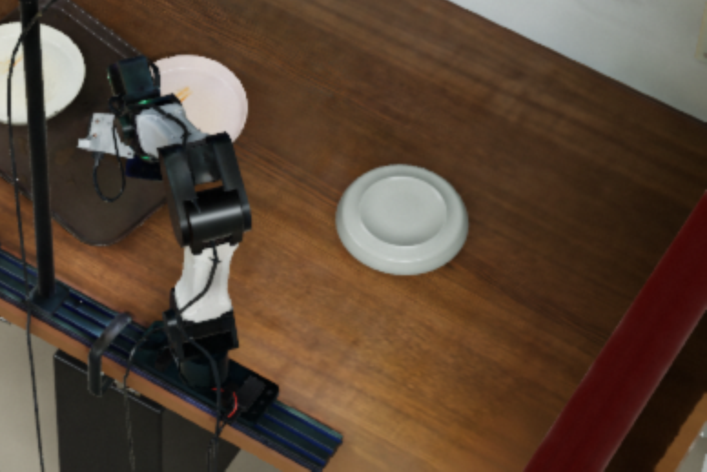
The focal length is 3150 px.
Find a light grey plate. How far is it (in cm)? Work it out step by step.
Location: (383, 212)
Edges: (335, 219), (468, 219)
Apparent span = 468 − 335 = 133 px
True span ≈ 18.3 cm
Distance = focal length × true span ÷ apparent span = 3150 × 18.3 ÷ 133 = 433.4 cm
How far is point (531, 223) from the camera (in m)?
4.376
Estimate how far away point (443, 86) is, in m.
4.537
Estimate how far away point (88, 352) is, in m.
4.269
